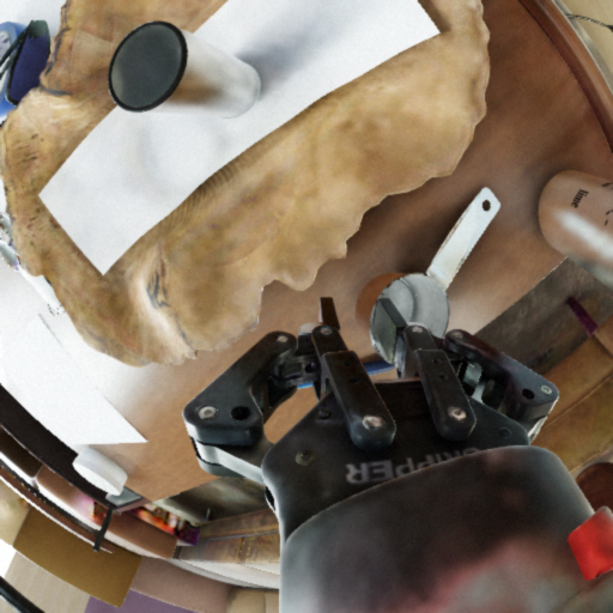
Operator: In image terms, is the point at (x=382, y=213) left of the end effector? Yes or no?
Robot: no
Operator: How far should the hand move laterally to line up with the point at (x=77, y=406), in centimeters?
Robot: Probably 35.7 cm left.
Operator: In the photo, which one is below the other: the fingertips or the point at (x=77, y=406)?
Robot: In the photo, the point at (x=77, y=406) is below the fingertips.
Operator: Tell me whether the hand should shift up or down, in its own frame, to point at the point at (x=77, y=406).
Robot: Go down.
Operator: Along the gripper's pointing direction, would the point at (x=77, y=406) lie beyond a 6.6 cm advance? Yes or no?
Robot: yes
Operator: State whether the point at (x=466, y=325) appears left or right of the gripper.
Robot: Right, judging by the image.
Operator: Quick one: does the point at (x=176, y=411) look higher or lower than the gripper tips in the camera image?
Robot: In the camera image, the point at (x=176, y=411) appears lower than the gripper tips.
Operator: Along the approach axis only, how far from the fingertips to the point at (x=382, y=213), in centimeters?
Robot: Something like 1.9 cm.
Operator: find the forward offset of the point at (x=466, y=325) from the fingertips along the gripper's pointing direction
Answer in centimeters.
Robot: It's 1.6 cm.
